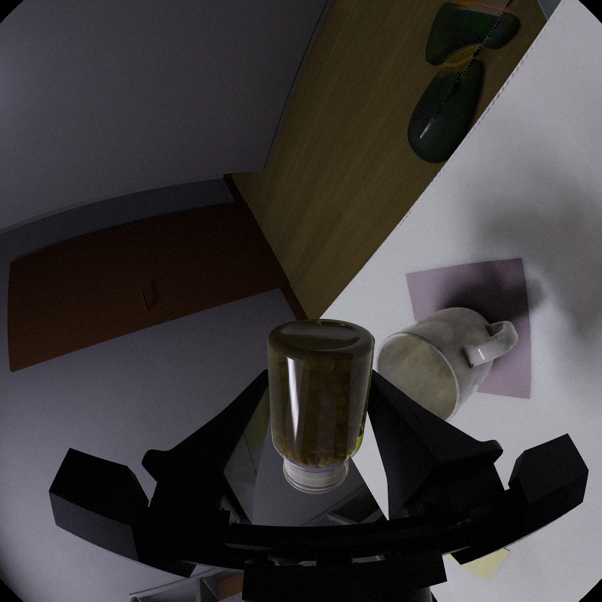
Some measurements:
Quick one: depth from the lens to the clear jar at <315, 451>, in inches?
~4.3 inches.
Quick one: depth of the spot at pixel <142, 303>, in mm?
~1560 millimetres.
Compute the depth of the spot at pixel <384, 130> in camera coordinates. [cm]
~97.7 centimetres.
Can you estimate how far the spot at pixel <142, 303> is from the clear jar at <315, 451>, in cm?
~175.7 centimetres.
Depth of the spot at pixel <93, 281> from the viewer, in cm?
~149.8 centimetres.
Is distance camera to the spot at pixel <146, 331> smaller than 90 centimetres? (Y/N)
N.
